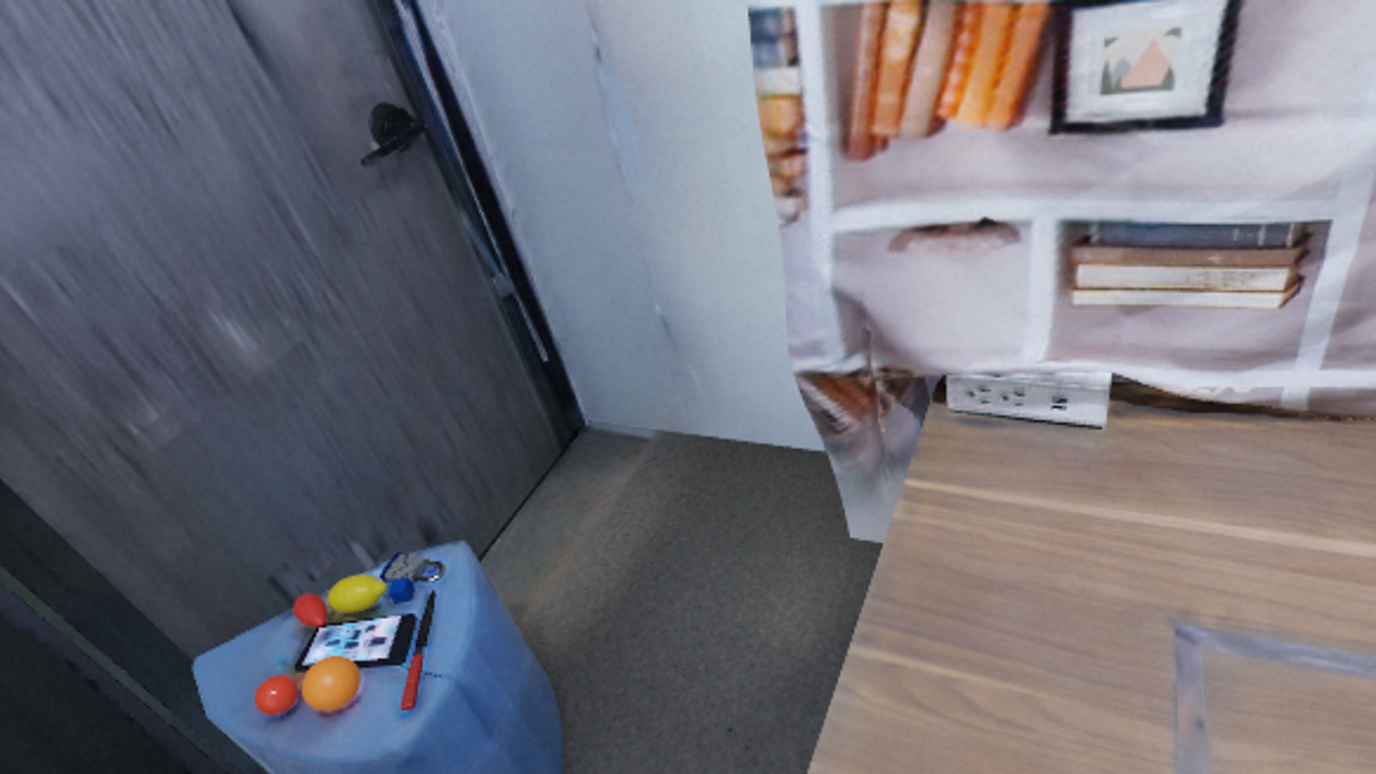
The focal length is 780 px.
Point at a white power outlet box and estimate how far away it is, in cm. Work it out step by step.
Position in the image: (1042, 397)
Edge pixels: (946, 401), (1109, 401)
Apparent size = 1109 - 946 = 163 px
True size ≈ 14.0 cm
Distance from the camera = focal length × true size / apparent size = 780 × 14.0 / 163 = 67.0 cm
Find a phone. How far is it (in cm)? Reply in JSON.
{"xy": [374, 652], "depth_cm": 117.0}
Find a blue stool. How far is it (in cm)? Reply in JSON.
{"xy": [487, 746], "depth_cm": 119.8}
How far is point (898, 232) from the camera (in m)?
0.638
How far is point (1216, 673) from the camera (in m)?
0.504
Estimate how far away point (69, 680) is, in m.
1.104
